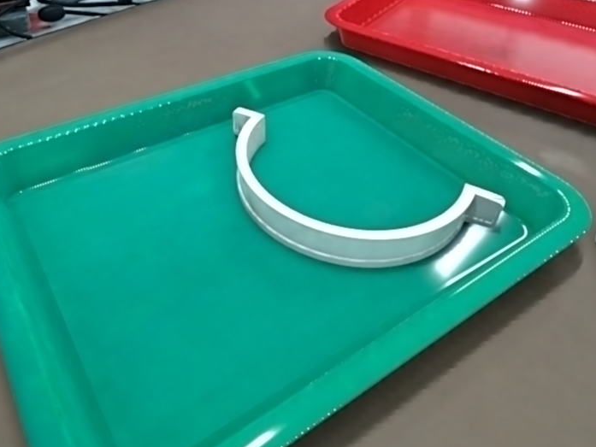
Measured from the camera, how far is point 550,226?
318 millimetres

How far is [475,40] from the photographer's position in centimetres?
56.5

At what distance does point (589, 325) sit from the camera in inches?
12.32

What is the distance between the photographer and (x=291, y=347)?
0.914ft

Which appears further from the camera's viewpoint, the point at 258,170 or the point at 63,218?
the point at 258,170

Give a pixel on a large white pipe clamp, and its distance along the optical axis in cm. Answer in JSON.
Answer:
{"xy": [313, 245], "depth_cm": 31.7}

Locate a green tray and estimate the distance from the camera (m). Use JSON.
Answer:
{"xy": [168, 254], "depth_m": 0.313}

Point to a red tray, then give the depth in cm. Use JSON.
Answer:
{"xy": [522, 21], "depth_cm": 61.2}

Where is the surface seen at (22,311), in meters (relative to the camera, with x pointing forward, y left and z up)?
(0.243, 0.133, -0.042)

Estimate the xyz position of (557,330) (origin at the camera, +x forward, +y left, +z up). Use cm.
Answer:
(30.8, -14.1, -5.6)

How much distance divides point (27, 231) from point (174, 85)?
0.21 meters

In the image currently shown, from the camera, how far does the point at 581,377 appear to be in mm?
289

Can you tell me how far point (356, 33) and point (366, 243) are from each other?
0.972 feet

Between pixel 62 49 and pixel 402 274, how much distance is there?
41.1 cm

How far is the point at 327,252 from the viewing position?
317 millimetres

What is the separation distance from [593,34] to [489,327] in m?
0.46

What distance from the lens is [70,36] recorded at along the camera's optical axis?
1.692 ft

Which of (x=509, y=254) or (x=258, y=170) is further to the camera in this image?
(x=258, y=170)

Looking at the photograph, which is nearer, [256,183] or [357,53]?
[256,183]

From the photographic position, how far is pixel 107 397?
0.25m
